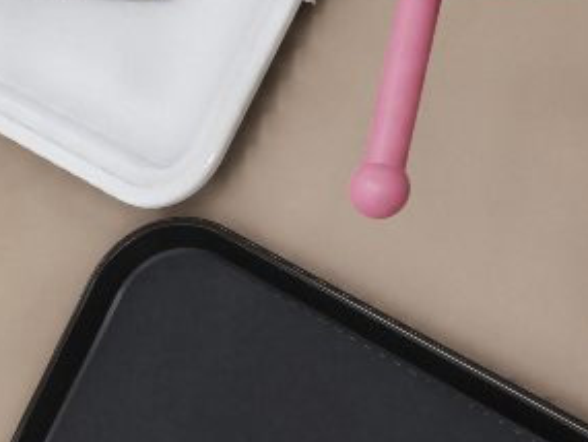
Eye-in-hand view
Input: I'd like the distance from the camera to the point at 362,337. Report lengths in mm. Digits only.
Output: 459
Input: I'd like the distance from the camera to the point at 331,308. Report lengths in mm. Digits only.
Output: 463
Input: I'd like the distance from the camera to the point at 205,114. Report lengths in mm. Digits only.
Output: 516
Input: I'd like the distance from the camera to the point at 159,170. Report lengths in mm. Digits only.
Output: 501
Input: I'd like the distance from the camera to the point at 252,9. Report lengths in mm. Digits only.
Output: 516
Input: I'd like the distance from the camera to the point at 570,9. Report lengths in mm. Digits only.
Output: 456
